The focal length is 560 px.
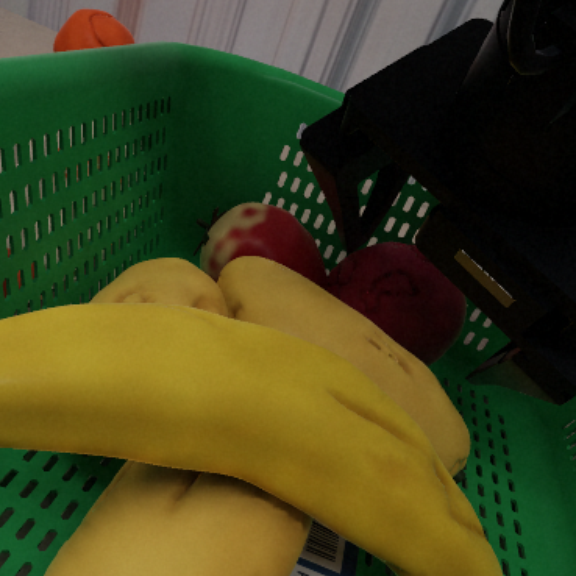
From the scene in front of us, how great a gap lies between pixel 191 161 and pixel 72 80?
109 millimetres

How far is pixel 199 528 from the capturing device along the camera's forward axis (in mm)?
114

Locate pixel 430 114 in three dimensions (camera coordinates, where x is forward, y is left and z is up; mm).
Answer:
(194, -42, 52)

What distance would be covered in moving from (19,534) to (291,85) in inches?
9.30

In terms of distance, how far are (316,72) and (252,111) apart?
15.96 inches

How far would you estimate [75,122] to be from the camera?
183 mm

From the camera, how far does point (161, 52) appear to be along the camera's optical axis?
0.242m

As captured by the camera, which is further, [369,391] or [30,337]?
[369,391]

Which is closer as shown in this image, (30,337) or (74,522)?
(30,337)

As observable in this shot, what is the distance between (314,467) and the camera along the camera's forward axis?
12.3 cm

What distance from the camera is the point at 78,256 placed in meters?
0.202

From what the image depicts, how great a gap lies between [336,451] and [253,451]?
0.066 ft

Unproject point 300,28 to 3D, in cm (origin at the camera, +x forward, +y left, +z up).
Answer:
(66.0, -0.5, 27.3)

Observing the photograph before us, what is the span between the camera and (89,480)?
16.9cm

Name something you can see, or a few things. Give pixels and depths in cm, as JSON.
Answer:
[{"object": "yellow curved fake banana", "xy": [217, 408], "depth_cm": 10.5}]

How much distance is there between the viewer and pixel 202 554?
0.362ft

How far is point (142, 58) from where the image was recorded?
22.5 centimetres
